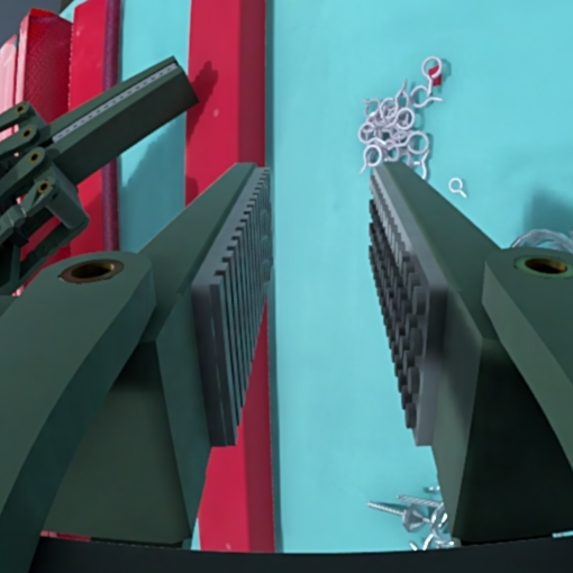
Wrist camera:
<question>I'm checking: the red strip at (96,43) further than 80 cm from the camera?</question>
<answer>Nope.</answer>
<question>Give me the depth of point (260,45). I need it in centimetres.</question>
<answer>Approximately 25.7 cm.</answer>
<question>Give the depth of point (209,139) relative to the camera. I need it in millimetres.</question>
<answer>Approximately 261 mm.</answer>
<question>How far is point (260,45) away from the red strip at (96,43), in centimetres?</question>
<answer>Approximately 15.9 cm.</answer>
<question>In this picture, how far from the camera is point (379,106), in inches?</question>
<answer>Approximately 8.3 in.</answer>
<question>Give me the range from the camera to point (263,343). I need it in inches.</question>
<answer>Approximately 10.2 in.</answer>
